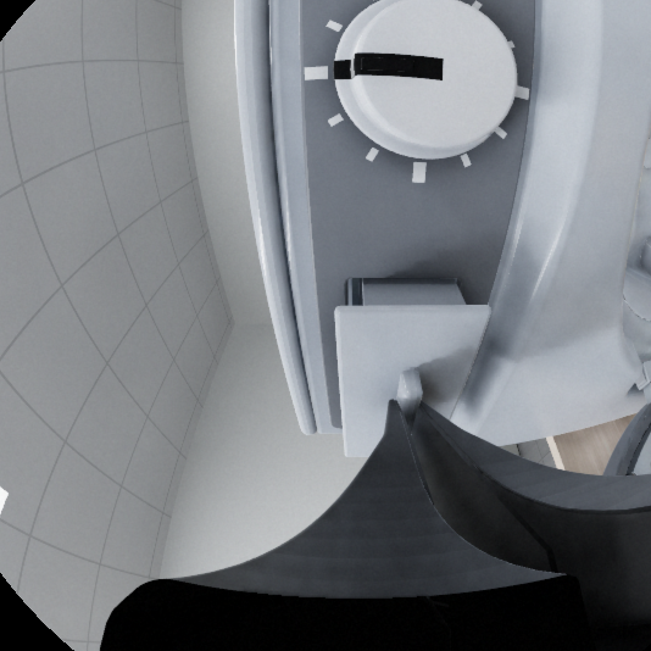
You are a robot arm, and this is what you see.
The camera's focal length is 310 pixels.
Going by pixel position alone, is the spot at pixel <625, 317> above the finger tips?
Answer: yes
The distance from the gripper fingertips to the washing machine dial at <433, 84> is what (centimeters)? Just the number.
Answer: 10.8
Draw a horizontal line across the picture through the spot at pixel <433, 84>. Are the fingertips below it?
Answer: yes
